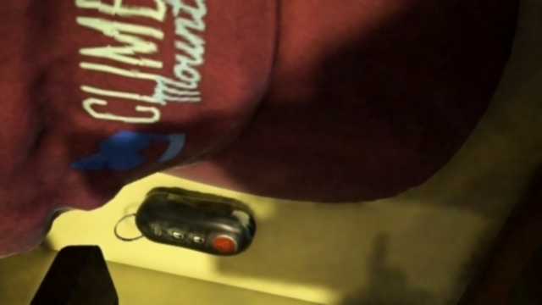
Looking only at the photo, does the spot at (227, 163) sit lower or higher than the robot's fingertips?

Higher

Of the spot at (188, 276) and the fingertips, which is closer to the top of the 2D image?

The fingertips

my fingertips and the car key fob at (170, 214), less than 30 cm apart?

Yes

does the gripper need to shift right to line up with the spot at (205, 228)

No

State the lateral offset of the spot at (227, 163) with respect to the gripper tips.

Left by 2.7 cm

